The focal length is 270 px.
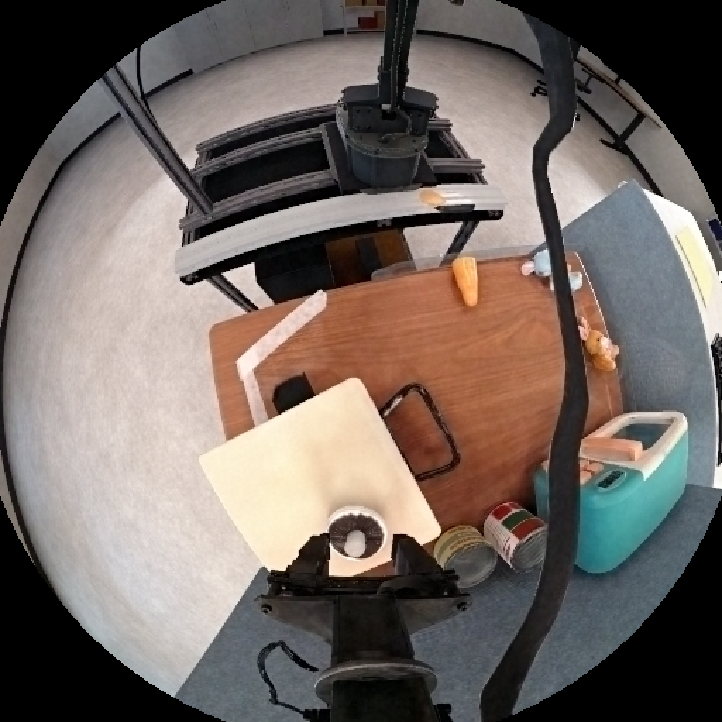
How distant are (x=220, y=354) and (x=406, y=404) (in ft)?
0.77

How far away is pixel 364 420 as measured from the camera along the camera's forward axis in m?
0.19

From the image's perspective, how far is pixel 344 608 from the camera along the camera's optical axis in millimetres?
74

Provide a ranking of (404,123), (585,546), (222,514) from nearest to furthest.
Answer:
(585,546) → (404,123) → (222,514)

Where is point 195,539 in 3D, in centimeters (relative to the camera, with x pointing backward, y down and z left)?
(-84.6, 80.9, 75.1)

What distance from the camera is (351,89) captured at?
176 millimetres

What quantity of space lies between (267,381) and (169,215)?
1534 millimetres

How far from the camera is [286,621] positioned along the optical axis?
7.6 centimetres

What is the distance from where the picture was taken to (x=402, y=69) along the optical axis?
12.5 cm

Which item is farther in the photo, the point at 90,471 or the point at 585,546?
the point at 90,471

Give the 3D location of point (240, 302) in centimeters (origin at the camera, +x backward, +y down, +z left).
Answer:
(-52.3, -12.6, 26.0)

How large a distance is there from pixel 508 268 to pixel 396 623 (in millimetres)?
391

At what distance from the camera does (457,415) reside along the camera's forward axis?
289 millimetres

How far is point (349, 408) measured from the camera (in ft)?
0.62

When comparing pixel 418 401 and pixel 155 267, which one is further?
pixel 155 267

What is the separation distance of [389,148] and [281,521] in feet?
1.23

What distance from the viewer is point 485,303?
1.013ft
